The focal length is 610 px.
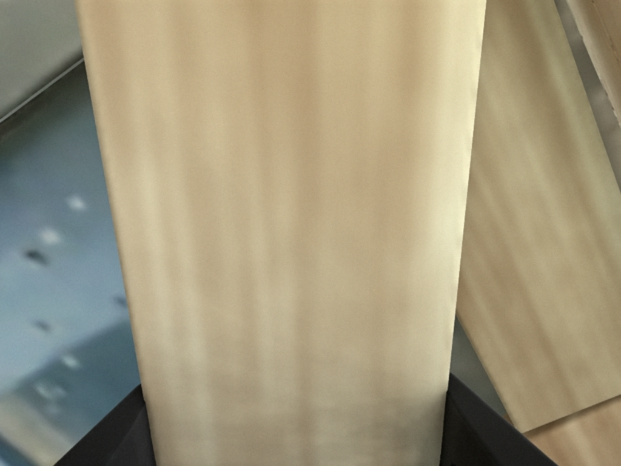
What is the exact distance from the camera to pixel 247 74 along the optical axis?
0.07 meters

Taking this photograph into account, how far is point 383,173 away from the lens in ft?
0.26

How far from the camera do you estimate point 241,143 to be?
77mm

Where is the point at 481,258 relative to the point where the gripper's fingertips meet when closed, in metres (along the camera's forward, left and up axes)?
(0.044, -0.045, 0.024)

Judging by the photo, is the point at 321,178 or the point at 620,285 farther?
the point at 620,285

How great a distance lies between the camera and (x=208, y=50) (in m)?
0.07

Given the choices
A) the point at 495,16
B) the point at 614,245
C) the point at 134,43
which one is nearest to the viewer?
the point at 134,43

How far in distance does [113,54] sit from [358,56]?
29 millimetres

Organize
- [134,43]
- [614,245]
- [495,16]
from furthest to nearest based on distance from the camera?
[614,245] → [495,16] → [134,43]

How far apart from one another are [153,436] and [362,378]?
0.04m

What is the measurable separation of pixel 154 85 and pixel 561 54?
9.4 cm

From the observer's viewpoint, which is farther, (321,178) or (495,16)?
(495,16)

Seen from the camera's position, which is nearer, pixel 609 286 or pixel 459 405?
pixel 459 405

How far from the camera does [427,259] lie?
8.5 centimetres

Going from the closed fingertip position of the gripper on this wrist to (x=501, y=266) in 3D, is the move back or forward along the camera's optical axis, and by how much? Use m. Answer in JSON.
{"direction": "forward", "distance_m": 0.045}

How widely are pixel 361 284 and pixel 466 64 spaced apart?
0.03m

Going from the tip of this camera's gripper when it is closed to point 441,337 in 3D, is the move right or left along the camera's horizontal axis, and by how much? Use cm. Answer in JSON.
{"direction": "right", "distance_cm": 2.2}

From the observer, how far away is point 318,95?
7.5 cm

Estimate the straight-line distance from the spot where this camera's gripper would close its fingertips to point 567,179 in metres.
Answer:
0.08

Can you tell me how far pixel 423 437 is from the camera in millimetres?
99

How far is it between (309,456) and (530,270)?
0.08 m

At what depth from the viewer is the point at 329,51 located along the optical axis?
7.2 centimetres

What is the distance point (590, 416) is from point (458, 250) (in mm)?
119

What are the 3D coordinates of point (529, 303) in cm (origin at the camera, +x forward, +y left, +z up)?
(15.7, -5.7, -1.8)

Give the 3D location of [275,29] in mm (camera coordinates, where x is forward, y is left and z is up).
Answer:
(71, 4, 24)

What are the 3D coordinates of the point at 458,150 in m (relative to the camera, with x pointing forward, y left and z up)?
(0.078, -0.019, 0.011)

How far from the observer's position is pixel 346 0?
70mm
